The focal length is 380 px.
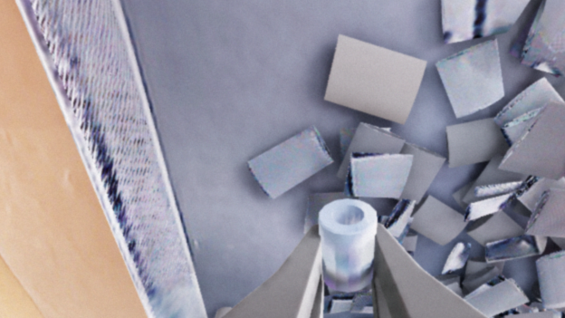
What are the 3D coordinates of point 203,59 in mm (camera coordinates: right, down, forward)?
(-25, -35, 151)

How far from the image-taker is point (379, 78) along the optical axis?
137 mm

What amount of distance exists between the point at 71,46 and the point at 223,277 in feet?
0.408

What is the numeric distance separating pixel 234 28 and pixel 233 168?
58 millimetres

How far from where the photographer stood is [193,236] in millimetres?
195

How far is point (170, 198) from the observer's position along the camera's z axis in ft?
0.606

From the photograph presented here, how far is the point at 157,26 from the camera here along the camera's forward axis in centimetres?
14.8

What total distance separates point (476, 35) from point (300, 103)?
70 millimetres

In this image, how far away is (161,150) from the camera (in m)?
0.173

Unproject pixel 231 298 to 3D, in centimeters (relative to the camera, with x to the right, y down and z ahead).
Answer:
(-2.5, 7.9, 21.5)

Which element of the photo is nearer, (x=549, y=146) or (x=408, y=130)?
(x=549, y=146)

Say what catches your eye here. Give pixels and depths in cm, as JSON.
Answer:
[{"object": "hollow cylinder", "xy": [349, 222], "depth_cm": 10.5}, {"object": "small rectangular plate", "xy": [498, 250], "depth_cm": 16.2}]

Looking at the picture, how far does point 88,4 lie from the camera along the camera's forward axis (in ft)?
0.459

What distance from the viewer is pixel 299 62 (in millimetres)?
145

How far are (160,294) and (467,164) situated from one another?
154 mm

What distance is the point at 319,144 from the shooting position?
0.506ft
